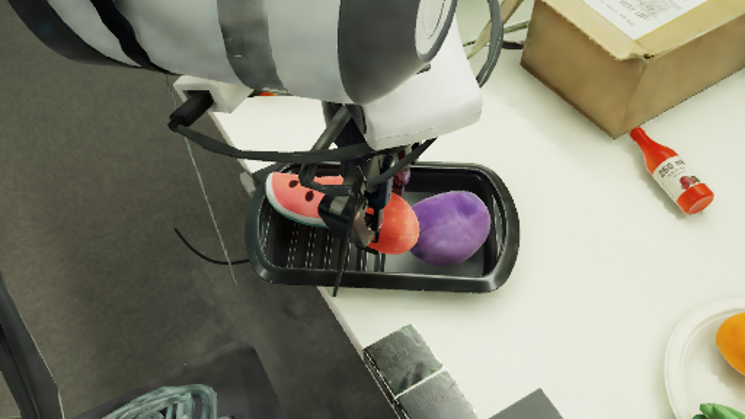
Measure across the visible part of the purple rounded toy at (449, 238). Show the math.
Real span ≈ 6.6 cm
Edges: (449, 192), (449, 266)
Span in the image = 266 − 192 = 74 px
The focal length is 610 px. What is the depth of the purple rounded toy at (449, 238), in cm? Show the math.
Depth = focal length × real span / span in the image = 610 × 6.6 / 74 = 54.4 cm
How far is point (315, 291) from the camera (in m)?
1.459
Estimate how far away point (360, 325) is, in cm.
54.2
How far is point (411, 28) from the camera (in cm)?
22.0
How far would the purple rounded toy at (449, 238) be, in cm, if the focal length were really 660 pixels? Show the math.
Depth = focal length × real span / span in the image = 660 × 6.6 / 74 = 58.9 cm
